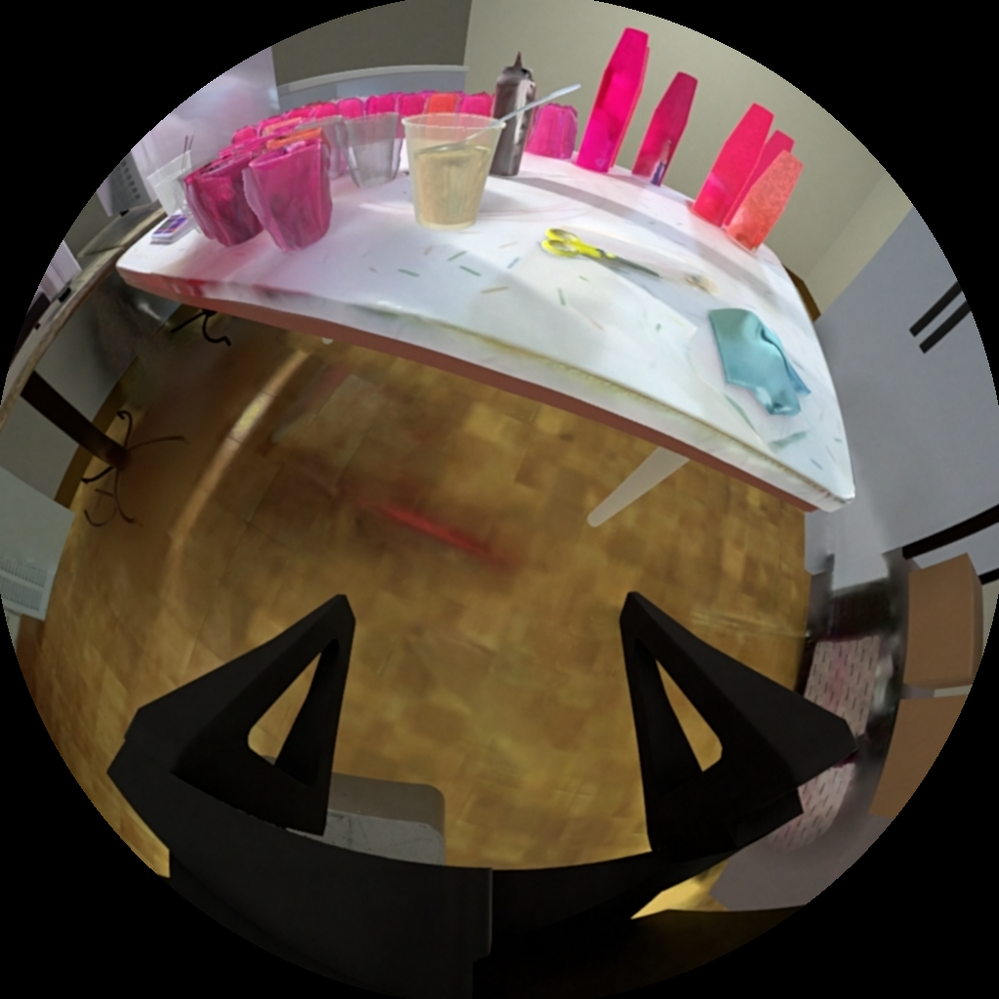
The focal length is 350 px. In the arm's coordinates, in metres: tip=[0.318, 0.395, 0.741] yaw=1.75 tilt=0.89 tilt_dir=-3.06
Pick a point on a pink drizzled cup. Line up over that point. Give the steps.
Pink drizzled cup: pixel (286, 174)
Going straight down, the gripper lands at: (459, 621)
Offset right in the image ~ -0.191 m
Offset up in the image ~ 0.329 m
Image right, in the arm's axes = (cos(yaw), sin(yaw)) = (cos(1.75), sin(1.75)) = (-0.178, 0.984)
Image up, in the arm's axes = (-sin(yaw), cos(yaw)) = (-0.984, -0.178)
Move = offset right * image right + offset up * image up = -0.191 * (-0.178, 0.984) + 0.329 * (-0.984, -0.178) = (-0.290, -0.247) m
Target = tip + move = (0.318, 0.395) + (-0.290, -0.247) = (0.028, 0.148) m
Distance to move = sqrt((-0.290)**2 + (-0.247)**2) = 0.381 m
Already lined up (within 0.02 m)? 0.381 >= 0.02, so no
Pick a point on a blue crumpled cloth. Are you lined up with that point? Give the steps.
Blue crumpled cloth: pixel (743, 340)
Going straight down, the gripper lands at: (459, 621)
Offset right in the image ~ 0.258 m
Offset up in the image ~ 0.238 m
Image right, in the arm's axes = (cos(yaw), sin(yaw)) = (cos(1.75), sin(1.75)) = (-0.178, 0.984)
Image up, in the arm's axes = (-sin(yaw), cos(yaw)) = (-0.984, -0.178)
Move = offset right * image right + offset up * image up = 0.258 * (-0.178, 0.984) + 0.238 * (-0.984, -0.178) = (-0.280, 0.212) m
Target = tip + move = (0.318, 0.395) + (-0.280, 0.212) = (0.038, 0.607) m
Distance to move = sqrt((-0.280)**2 + 0.212**2) = 0.351 m
Lined up (within 0.02 m)? 0.351 >= 0.02, so no
